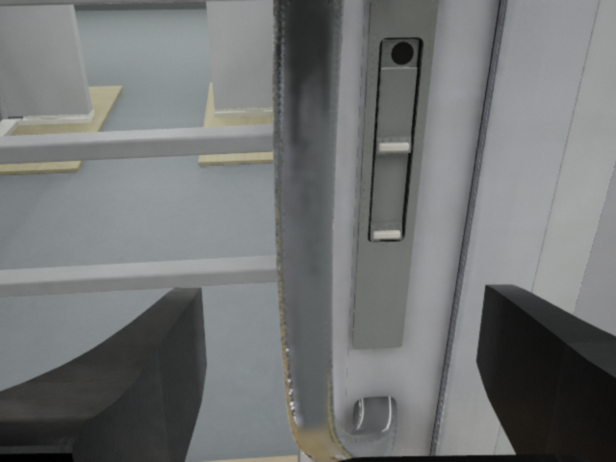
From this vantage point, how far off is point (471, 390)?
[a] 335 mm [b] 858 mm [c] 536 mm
a
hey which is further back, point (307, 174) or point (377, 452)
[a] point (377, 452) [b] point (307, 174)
a
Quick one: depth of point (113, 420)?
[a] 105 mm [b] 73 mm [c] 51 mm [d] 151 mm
b
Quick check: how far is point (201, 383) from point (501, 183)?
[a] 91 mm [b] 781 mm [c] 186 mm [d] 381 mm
c
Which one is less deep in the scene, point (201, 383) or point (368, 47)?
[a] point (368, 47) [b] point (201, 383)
b
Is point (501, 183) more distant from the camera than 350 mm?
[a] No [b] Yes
a
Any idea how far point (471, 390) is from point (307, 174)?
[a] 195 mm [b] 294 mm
a
